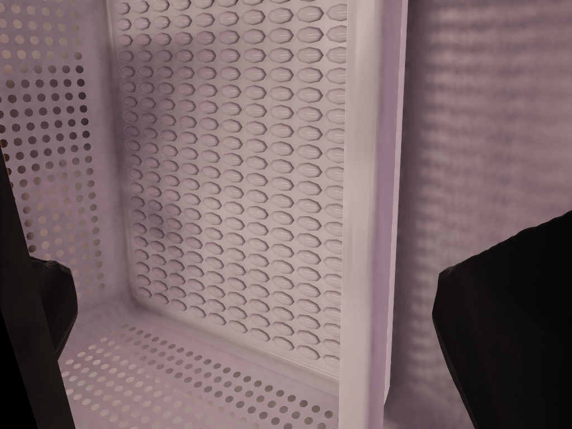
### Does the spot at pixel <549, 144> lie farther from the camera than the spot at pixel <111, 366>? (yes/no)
no

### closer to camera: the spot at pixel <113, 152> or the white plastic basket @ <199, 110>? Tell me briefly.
Closer: the white plastic basket @ <199, 110>

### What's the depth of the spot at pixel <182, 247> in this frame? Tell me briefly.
0.349 meters or so.

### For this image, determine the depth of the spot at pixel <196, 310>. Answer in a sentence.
It's roughly 0.352 meters from the lens.

